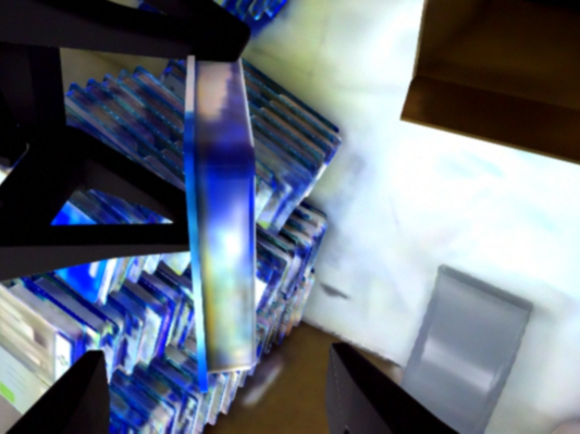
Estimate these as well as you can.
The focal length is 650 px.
Operator: Is the gripper's aim off the flat rectangular pack at (212, 112) by no more than 20 mm? Reply YES or NO.
Robot: NO
Operator: How far is the fingertip position from the blue white pack at (136, 330)?
Robot: approximately 357 mm
Operator: Measure the gap from the fingertips to point (578, 176).
Robot: approximately 418 mm
Operator: How far is the flat rectangular pack at (212, 112) from where the picture was taken?
Robot: approximately 140 mm
Operator: Check the distance from my fingertips to point (107, 304).
Robot: approximately 360 mm
Operator: In 3D, how far are the fingertips from point (409, 212)?
Robot: approximately 449 mm
